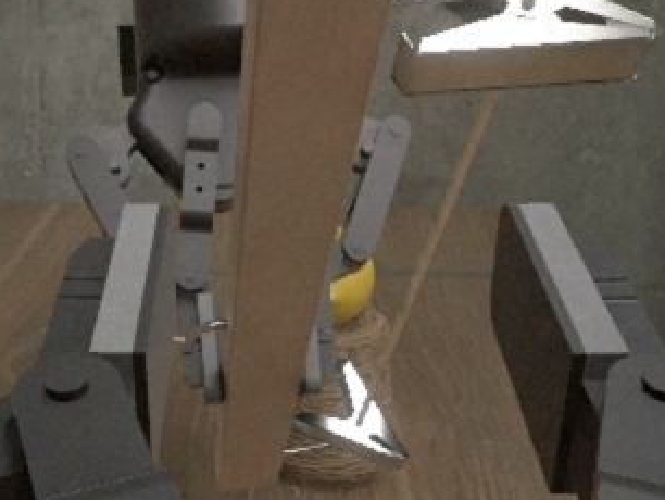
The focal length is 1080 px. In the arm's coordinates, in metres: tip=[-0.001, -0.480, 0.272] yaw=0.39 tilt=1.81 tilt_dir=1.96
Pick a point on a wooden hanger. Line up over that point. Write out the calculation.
Wooden hanger: at (574, 35)
Going straight down, the gripper lands: below the image
Error right in the image ≈ 0.055 m
Error up in the image ≈ 0.074 m
Image right, in the arm's axes = (cos(yaw), sin(yaw)) = (cos(0.39), sin(0.39)) = (0.925, 0.380)
Image up, in the arm's axes = (-sin(yaw), cos(yaw)) = (-0.380, 0.925)
Move = error right × image right + error up × image up = 0.055 × (0.925, 0.380) + 0.074 × (-0.380, 0.925) = (0.023, 0.089) m
Goal = tip + move = (-0.001, -0.480) + (0.023, 0.089) = (0.022, -0.391) m
Length of the move = √(0.023² + 0.089²) = 0.092 m
Lined up before the move (within 0.02 m)? 0.092 ≥ 0.02, so no
